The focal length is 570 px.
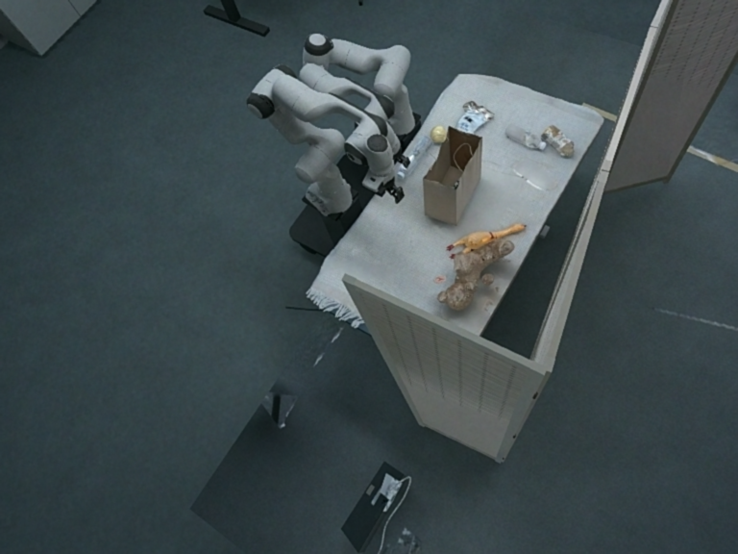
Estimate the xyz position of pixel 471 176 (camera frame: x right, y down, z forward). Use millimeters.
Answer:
(424, -416, 2341)

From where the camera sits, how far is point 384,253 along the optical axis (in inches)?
95.96

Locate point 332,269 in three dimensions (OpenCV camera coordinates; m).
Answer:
(-0.160, -0.031, 2.443)

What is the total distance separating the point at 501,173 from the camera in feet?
8.250

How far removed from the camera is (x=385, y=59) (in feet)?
7.770

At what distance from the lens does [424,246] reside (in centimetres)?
242.2

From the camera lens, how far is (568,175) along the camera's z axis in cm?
245.9

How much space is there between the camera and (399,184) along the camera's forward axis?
2573mm

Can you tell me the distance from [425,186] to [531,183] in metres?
0.524

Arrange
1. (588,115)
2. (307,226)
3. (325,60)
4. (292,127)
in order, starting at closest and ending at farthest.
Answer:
(292,127)
(325,60)
(588,115)
(307,226)

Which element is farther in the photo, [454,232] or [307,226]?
[307,226]

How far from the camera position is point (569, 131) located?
2.552 metres

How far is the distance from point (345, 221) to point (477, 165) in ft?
2.107

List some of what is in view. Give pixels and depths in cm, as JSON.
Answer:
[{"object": "brown paper bag", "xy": [436, 188], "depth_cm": 225.6}, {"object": "orange rubber chicken", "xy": [472, 242], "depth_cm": 233.1}, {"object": "clear bottle", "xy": [510, 129], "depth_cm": 254.3}, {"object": "lumpy brown toy", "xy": [463, 284], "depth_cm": 221.4}]

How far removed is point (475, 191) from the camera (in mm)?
2496

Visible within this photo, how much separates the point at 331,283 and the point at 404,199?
50.6 centimetres

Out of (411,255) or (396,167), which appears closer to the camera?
(411,255)

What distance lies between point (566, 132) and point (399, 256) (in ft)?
3.142
